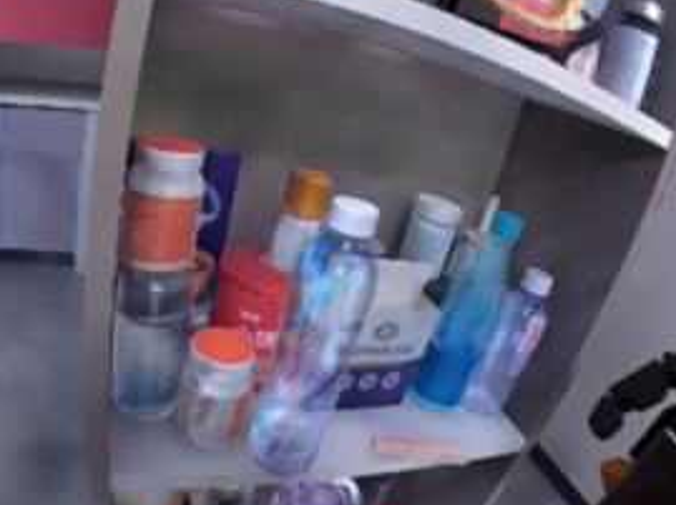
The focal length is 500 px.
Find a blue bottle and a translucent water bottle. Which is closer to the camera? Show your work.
Blue bottle: pixel (441, 358), depth ≈ 50.7 cm
Translucent water bottle: pixel (280, 435), depth ≈ 37.7 cm
Compare the depths: 37.7 < 50.7
Closer to the camera: translucent water bottle
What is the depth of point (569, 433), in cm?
169.4
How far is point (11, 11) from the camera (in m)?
0.355
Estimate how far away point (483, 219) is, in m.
0.591
